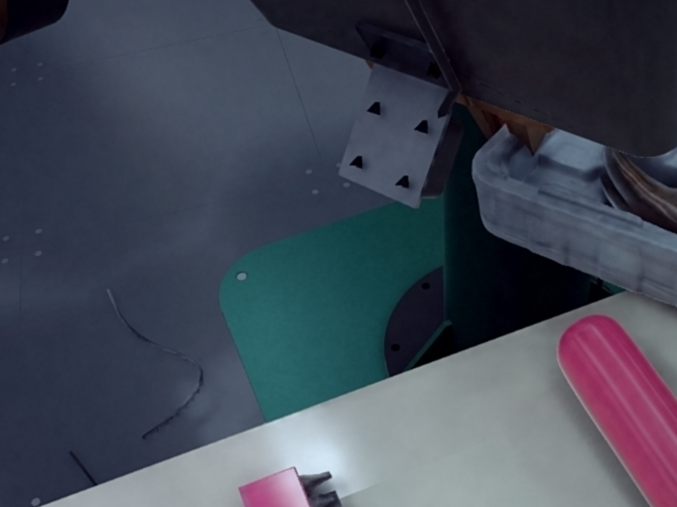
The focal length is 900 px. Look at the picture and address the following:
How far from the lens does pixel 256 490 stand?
23.7 centimetres

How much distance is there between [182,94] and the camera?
1680 mm

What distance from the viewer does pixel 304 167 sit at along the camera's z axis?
4.926 feet

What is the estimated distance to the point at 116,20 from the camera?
6.204 ft

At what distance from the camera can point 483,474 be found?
245mm

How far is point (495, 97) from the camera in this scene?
0.796 ft

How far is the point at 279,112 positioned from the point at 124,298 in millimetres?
476

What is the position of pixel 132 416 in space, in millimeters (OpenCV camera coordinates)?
(-271, 214, 1180)

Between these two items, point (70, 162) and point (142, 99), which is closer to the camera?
point (70, 162)

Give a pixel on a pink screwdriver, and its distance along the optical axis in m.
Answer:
[610,384], 0.235 m

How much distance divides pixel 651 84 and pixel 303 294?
786 mm

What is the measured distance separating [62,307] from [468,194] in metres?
0.829

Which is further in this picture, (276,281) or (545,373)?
(276,281)

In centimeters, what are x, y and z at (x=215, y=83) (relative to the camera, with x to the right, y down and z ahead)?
(-23.1, -31.9, 169.5)

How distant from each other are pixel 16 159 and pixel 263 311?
2.729 ft

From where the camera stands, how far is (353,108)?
1601mm

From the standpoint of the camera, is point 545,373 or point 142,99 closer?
point 545,373

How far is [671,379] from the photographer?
26.1 cm
